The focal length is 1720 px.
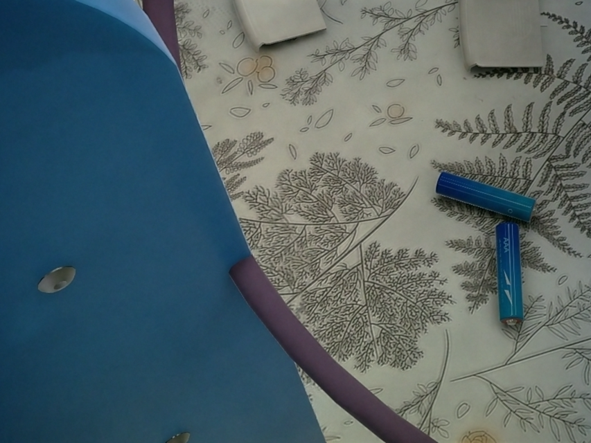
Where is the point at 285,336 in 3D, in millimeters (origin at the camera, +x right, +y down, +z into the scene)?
(-2, 25, 371)

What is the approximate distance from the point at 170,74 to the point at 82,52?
0.023 m

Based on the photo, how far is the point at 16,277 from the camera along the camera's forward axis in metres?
0.317

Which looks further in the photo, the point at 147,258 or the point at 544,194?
the point at 544,194

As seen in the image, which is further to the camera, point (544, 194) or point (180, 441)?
point (544, 194)

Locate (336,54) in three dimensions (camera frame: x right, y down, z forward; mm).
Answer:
(19, -76, 785)

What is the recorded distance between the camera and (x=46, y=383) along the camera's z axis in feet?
1.208

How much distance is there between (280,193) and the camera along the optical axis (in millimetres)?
763

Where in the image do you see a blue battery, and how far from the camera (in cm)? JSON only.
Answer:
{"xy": [513, 317], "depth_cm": 72.0}

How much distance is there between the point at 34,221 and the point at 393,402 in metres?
0.437

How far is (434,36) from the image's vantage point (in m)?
0.783

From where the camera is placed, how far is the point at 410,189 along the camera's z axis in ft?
2.484

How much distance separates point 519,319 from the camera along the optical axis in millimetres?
722

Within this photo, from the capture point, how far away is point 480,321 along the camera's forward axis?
2.401 ft

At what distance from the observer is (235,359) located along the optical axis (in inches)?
16.48

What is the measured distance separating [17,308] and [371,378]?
0.412 m

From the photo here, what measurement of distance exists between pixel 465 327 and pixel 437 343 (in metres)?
0.014

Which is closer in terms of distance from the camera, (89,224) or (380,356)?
(89,224)
